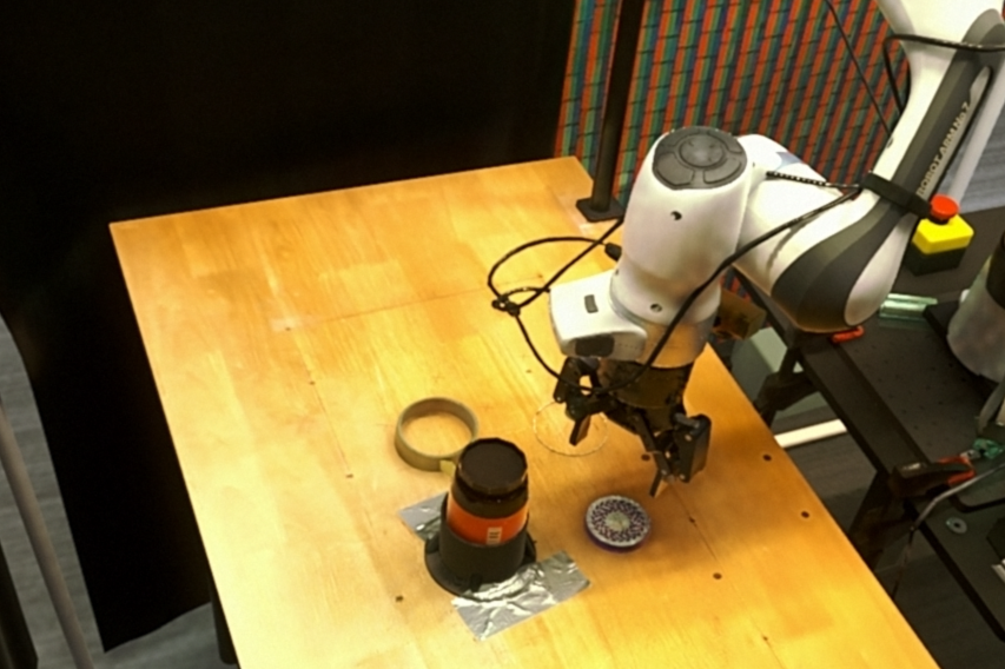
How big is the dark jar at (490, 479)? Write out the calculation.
Actual span ~ 9.5 cm
Edges: (483, 543), (496, 437)
Span in pixels = sqrt((496 - 483)**2 + (543 - 437)**2) = 107 px
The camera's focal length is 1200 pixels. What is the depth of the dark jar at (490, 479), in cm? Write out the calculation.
Distance from the camera = focal length * actual span / span in pixels = 1200 * 9.5 / 107 = 106.5 cm
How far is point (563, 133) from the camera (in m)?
1.913
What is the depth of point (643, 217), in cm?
88.1
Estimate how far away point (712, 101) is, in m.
2.005
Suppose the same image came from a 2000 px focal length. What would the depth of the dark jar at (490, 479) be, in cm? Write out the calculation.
Distance from the camera = focal length * actual span / span in pixels = 2000 * 9.5 / 107 = 177.6 cm
